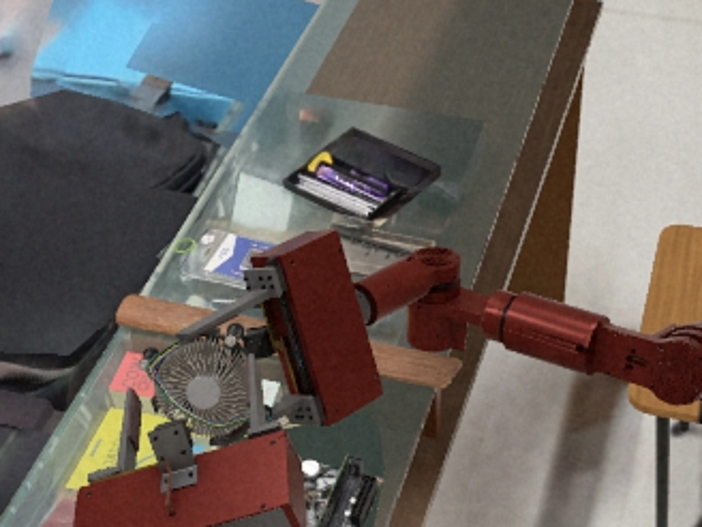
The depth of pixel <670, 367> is 4.2 feet.
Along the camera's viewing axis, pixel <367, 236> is 5.3 feet out.
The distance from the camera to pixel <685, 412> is 6.0 feet.
